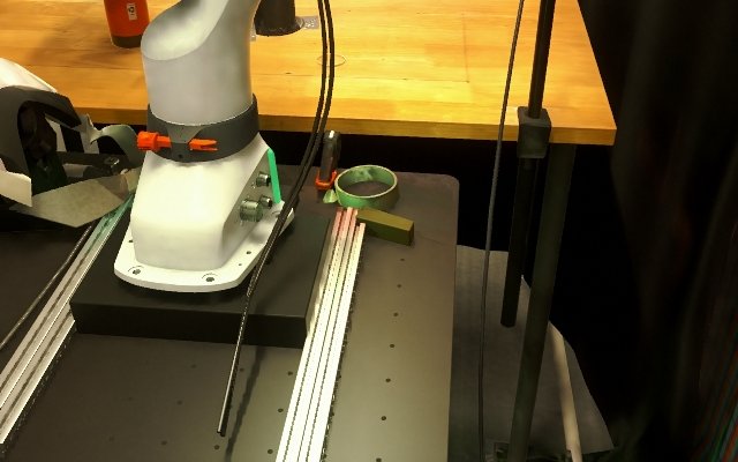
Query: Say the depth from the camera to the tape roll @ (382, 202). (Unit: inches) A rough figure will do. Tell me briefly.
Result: Around 42 inches.
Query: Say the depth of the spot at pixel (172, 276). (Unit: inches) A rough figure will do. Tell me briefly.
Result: Around 33 inches.
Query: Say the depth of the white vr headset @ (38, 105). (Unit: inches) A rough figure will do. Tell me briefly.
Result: Around 40 inches.
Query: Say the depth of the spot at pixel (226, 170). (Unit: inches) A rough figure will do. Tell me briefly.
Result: Around 34 inches.
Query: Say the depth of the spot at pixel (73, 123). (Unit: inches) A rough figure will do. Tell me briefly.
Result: Around 42 inches.
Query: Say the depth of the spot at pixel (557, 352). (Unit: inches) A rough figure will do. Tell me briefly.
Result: Around 79 inches.
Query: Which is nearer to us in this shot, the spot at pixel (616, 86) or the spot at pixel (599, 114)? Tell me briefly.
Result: Going with the spot at pixel (599, 114).
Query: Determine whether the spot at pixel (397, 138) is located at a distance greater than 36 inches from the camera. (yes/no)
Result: yes
